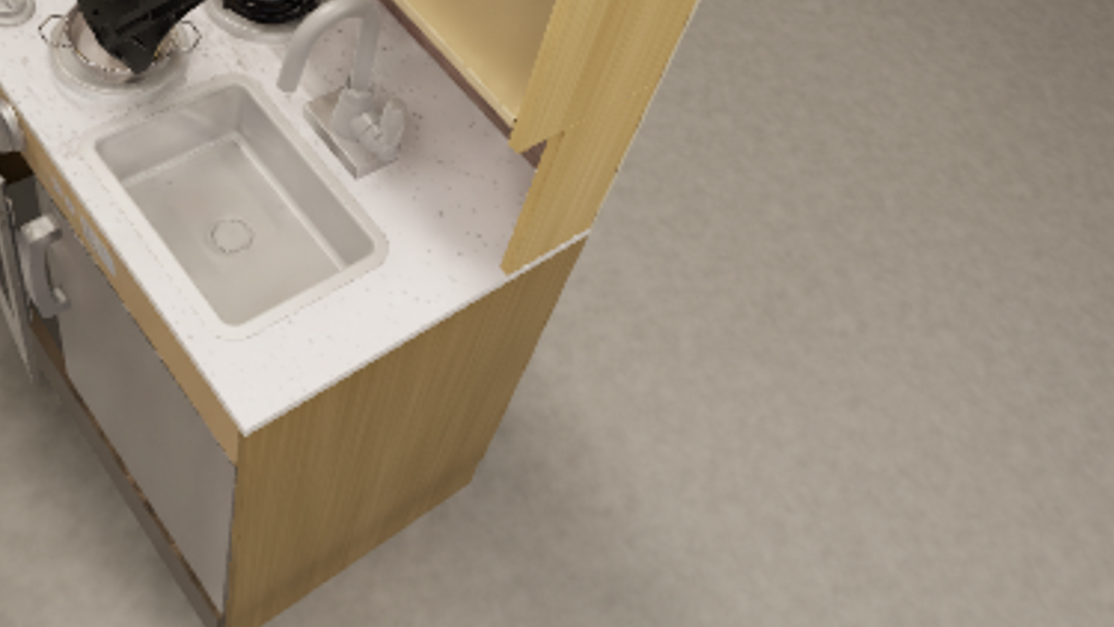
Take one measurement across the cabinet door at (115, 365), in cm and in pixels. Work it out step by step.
True size ≈ 38.0 cm
Edge pixels: (24, 223), (231, 545)
Size in the image = √((231 - 24)² + (545 - 223)²) = 383 px
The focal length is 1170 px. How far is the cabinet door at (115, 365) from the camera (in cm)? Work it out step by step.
Distance from the camera = focal length × true size / size in the image = 1170 × 38.0 / 383 = 116.1 cm
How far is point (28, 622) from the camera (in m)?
1.400
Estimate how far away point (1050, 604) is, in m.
1.672
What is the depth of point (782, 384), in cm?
180.6
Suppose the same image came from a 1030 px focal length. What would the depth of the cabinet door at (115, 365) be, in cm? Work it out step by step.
Distance from the camera = focal length × true size / size in the image = 1030 × 38.0 / 383 = 102.2 cm
